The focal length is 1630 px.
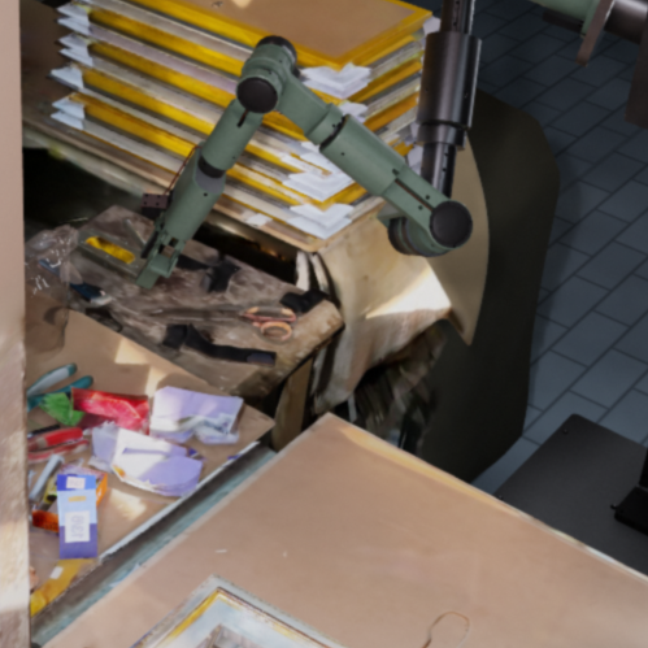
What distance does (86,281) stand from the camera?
234.0 centimetres

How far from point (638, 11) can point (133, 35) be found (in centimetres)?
74.7

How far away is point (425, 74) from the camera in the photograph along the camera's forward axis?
2153 mm

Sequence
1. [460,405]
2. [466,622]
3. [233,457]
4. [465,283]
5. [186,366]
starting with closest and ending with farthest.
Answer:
[466,622] < [233,457] < [186,366] < [465,283] < [460,405]

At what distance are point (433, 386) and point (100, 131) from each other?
0.819 meters

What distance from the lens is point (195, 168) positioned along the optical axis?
81.26 inches

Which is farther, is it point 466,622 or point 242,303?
point 242,303

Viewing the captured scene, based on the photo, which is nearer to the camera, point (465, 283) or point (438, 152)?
point (438, 152)

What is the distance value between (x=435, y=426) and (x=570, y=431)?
28.6cm

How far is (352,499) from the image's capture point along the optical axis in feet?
6.333

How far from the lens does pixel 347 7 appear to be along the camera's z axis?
7.690 ft

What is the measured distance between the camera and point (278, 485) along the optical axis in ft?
6.362

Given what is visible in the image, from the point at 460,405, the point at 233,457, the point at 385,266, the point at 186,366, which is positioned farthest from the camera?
the point at 460,405

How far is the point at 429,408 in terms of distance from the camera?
2.979 meters

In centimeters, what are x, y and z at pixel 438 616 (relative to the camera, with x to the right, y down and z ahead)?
(12.5, 31.9, 178.8)

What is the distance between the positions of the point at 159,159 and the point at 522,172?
813mm

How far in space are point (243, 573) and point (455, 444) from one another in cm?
137.1

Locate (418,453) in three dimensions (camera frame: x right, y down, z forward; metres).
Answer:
(0.175, 0.240, 3.023)

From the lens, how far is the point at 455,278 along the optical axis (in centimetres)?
270.4

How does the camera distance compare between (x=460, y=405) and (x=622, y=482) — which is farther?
(x=460, y=405)

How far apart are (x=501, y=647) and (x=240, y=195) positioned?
2.848ft

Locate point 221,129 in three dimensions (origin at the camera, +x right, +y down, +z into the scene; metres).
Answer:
(-0.127, -0.242, 2.019)

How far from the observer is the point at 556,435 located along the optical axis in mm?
2840
